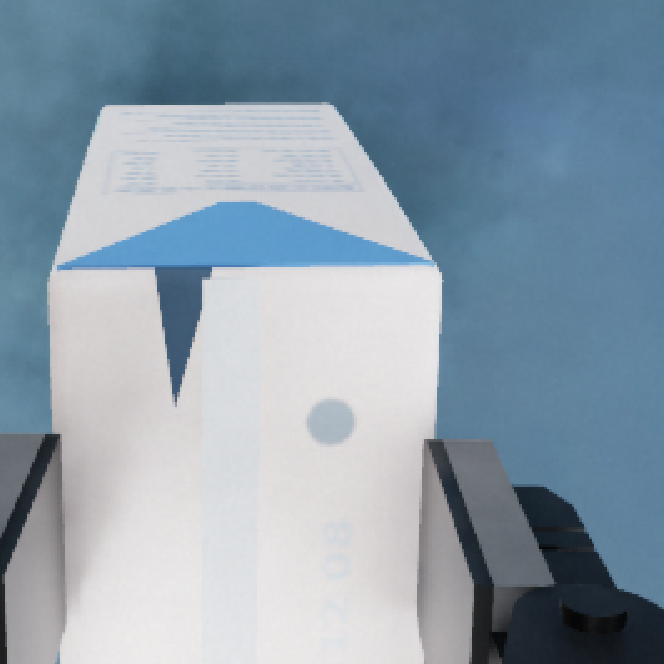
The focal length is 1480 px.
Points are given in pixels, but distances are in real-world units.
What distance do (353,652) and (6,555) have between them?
5.2 cm

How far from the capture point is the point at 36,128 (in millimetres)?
275

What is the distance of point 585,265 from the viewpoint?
0.946 feet

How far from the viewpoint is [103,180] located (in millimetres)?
188

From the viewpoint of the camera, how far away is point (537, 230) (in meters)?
0.29

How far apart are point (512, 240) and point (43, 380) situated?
9.5 cm

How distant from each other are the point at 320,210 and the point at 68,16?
0.382 feet

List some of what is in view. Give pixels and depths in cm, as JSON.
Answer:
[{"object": "white carton", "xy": [188, 600], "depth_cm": 15.9}]

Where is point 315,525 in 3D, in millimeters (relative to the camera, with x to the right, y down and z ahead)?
(-2, 21, 158)

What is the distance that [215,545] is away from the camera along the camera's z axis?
0.16m

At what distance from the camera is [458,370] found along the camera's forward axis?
293 millimetres

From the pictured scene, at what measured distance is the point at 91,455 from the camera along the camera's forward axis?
15.3cm

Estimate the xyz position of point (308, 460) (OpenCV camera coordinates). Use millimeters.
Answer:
(-3, 13, 156)

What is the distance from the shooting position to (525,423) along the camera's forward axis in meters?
0.30
